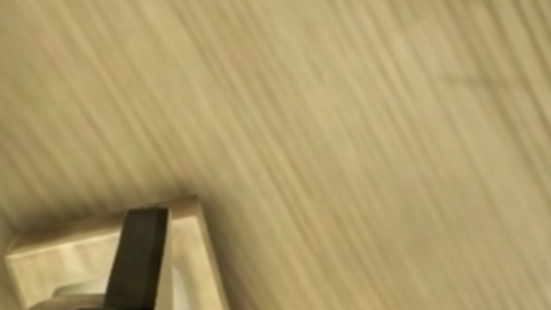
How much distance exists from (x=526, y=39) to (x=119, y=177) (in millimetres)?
113

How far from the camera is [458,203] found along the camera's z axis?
0.27 m

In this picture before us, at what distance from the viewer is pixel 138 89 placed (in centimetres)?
24.8

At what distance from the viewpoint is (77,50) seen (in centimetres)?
24.3

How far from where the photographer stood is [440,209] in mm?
266

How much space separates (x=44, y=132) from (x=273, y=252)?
72 millimetres

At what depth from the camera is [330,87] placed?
0.25 m

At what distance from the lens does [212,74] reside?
0.812ft

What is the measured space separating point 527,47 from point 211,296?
0.11 metres

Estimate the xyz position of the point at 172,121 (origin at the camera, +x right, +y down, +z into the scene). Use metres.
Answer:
(-0.027, -0.009, 0.252)

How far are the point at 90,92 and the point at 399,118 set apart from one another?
8.2 cm

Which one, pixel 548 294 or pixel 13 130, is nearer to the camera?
pixel 13 130

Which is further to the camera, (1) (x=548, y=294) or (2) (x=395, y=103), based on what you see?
(1) (x=548, y=294)

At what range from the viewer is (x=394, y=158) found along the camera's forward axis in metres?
0.26

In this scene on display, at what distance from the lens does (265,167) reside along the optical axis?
258 millimetres

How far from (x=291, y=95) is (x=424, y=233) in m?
0.06

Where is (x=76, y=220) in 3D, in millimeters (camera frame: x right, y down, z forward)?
(-55, 18, 260)

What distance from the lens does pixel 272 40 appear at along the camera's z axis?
0.804ft

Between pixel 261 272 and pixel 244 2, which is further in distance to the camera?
pixel 261 272

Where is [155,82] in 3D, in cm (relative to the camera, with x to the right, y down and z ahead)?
(-3.2, -1.9, 24.8)

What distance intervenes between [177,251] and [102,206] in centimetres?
2.6
